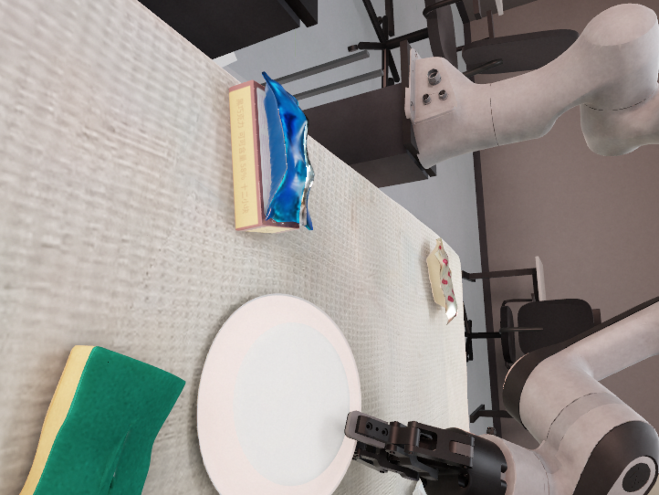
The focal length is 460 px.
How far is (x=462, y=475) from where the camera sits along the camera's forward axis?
0.402 m

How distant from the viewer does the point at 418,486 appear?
2.198ft

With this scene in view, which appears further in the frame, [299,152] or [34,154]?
[299,152]

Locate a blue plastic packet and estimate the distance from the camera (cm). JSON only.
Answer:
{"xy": [292, 196], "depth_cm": 37.8}

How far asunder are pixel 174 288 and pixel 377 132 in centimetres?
63.5

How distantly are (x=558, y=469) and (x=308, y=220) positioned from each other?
351 millimetres

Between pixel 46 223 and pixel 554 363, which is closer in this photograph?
pixel 46 223

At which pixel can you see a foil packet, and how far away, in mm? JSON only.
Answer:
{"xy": [437, 279], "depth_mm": 839}

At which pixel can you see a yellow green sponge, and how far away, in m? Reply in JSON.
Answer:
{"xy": [88, 417], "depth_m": 0.220}

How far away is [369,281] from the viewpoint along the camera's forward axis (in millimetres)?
608

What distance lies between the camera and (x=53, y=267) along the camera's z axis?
0.243 meters

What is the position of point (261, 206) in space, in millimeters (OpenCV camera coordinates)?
(-53, -31, 368)

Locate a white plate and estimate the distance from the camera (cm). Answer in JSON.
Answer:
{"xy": [289, 419], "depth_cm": 35.2}

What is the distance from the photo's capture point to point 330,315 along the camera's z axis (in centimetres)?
50.4

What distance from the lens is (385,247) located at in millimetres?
677

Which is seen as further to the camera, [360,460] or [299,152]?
[360,460]

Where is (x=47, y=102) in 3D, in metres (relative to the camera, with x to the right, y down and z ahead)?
(-0.148, -0.075, 0.253)

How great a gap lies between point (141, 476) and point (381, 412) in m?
0.402

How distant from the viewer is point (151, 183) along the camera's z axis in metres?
0.307

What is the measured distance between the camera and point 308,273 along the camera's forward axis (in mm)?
472

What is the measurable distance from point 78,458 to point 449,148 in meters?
0.767
